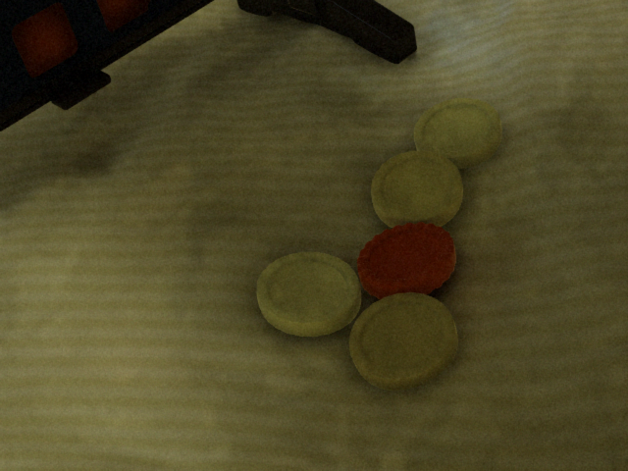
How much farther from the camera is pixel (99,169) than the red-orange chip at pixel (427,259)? I'd say 7.2 cm.
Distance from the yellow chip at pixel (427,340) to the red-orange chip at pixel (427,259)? Around 3.2 cm, point to point.
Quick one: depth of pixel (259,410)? It's 27.1 cm away.
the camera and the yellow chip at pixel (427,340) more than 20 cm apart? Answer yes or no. Yes.
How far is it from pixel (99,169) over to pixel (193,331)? It comes to 10.4 cm.
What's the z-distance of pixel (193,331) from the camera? That's 29.6 cm.
